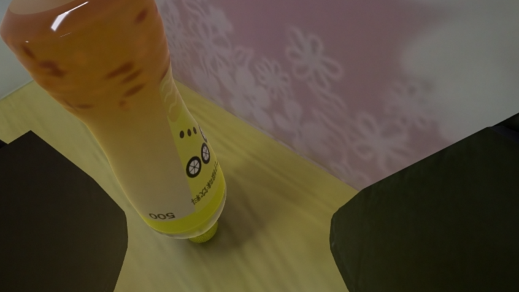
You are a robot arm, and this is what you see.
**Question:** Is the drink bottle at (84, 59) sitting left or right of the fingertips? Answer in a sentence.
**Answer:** Relative to the end effector, the drink bottle at (84, 59) falls on the left.

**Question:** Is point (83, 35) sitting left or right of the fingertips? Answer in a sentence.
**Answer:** Relative to the end effector, point (83, 35) falls on the left.

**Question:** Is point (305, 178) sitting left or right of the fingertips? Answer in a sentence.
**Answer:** Relative to the end effector, point (305, 178) falls on the right.

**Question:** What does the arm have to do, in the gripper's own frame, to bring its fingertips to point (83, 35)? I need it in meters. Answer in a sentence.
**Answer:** The hand-frame displacement from the fingertips to point (83, 35) is 0.052m to the left, 0.042m up and 0.048m forward.

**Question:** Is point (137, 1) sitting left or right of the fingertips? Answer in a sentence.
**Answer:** Relative to the end effector, point (137, 1) falls on the left.

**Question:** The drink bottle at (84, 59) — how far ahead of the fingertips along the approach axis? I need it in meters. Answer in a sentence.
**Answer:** Ignoring sideways offset, the drink bottle at (84, 59) is ahead of the fingertips along the gripper's pointing direction by 0.051m.

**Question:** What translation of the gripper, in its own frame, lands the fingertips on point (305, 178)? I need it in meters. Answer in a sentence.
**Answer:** In the end effector's own frame, reaching point (305, 178) takes a move of 0.081m to the right, 0.090m down and 0.194m forward.

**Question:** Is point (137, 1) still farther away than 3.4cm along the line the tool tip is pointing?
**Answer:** yep

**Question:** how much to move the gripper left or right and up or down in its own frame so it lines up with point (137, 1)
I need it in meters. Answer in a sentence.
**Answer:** To center point (137, 1) on the tool axis, the gripper moves 0.034m to the left and 0.055m up.

